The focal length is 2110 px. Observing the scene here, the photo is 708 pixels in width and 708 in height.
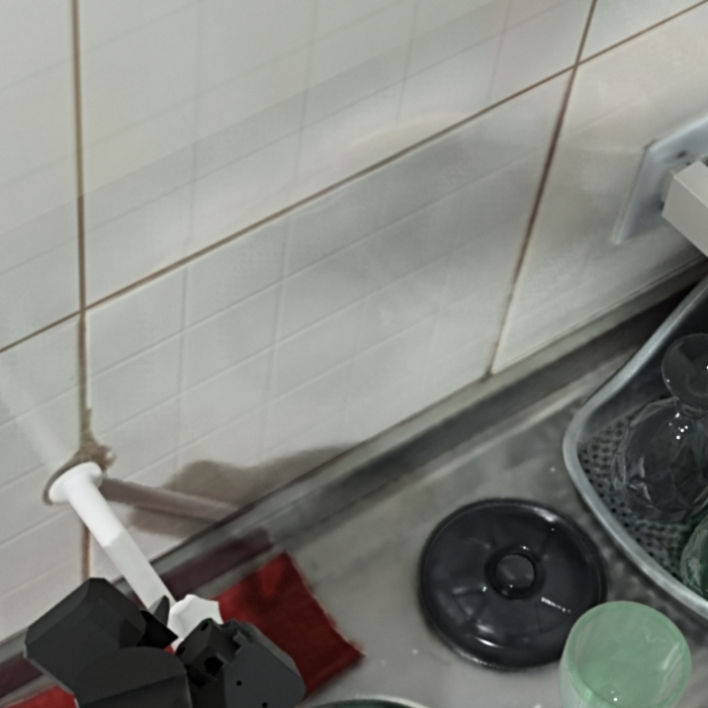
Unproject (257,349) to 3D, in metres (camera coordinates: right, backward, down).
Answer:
(-0.062, -1.352, -0.003)

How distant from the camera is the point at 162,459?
1390mm

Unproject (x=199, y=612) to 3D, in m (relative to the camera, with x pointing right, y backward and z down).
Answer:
(-0.091, -1.241, 0.153)

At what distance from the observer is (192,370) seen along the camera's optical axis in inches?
51.99

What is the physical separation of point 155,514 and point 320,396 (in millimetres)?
140

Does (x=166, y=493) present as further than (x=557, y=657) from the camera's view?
No

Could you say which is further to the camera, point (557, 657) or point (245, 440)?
point (557, 657)

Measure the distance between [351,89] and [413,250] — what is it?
217 millimetres

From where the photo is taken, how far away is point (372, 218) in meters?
1.312

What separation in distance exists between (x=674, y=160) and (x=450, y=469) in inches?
11.58

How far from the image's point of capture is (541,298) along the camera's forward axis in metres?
1.568

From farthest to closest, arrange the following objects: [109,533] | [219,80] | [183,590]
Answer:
[183,590], [109,533], [219,80]

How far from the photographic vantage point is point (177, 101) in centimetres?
108.7

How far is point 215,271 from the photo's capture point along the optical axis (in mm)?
1244

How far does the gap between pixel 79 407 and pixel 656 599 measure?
531mm

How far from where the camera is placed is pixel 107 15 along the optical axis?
1.000 meters

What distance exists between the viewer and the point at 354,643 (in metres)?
1.545

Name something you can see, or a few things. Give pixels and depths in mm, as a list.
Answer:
- black round pot lid (535, 585): 1572 mm
- upturned goblet (687, 459): 1564 mm
- light green goblet (639, 661): 1448 mm
